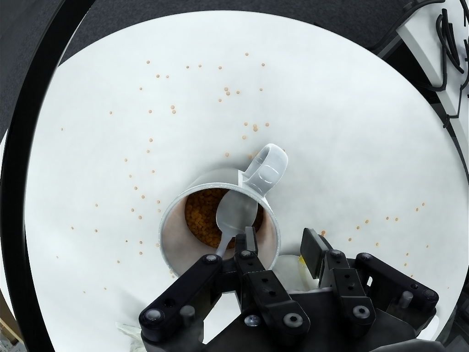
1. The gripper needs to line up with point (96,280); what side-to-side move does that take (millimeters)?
247 mm left.
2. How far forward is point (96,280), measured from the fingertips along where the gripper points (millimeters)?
84 mm.
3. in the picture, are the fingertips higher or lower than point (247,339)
Higher.
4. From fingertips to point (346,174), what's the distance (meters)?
0.139 m.
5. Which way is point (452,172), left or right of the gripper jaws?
Right.
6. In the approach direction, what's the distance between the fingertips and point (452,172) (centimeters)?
9.2 cm.
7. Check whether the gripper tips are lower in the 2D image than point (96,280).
No.
